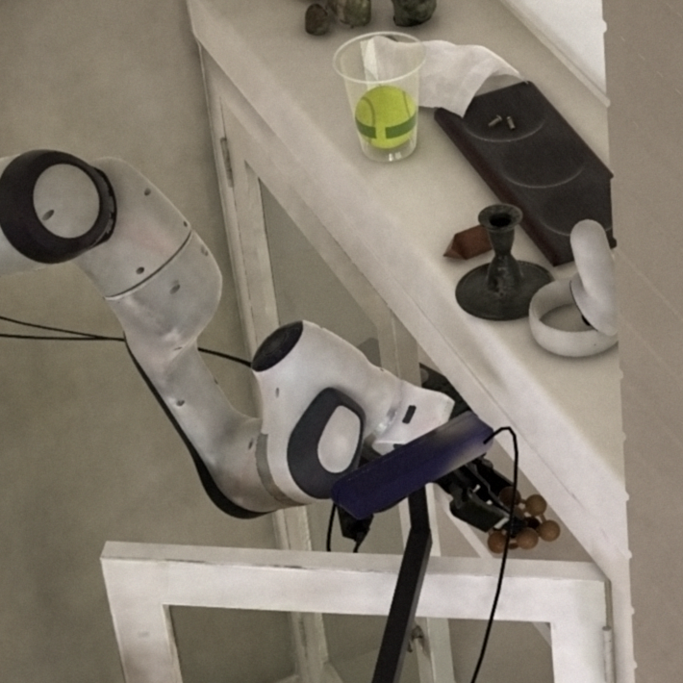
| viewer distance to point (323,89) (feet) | 10.0 |
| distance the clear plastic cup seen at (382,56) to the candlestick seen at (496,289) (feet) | 1.1 |
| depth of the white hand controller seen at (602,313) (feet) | 8.6 |
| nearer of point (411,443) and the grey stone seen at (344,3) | point (411,443) |
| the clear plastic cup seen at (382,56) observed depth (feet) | 9.6 |
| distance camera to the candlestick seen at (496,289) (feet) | 8.9 |
